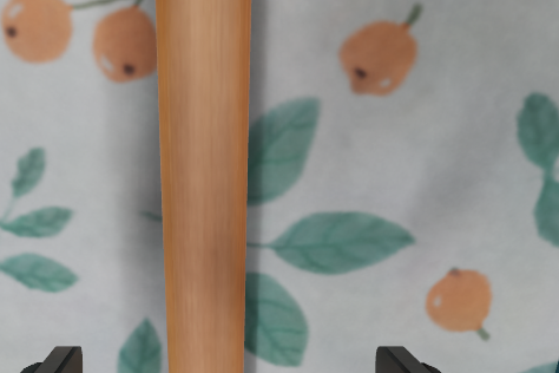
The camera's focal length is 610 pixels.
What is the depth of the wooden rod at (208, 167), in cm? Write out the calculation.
Real size ~ 2.6 cm
Opposite edges: (160, 167), (247, 167)
Apparent size = 247 - 160 = 87 px
Distance = focal length * real size / apparent size = 610 * 2.6 / 87 = 18.2 cm
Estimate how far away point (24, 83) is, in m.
0.191
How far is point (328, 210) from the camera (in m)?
0.210
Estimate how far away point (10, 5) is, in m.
0.181
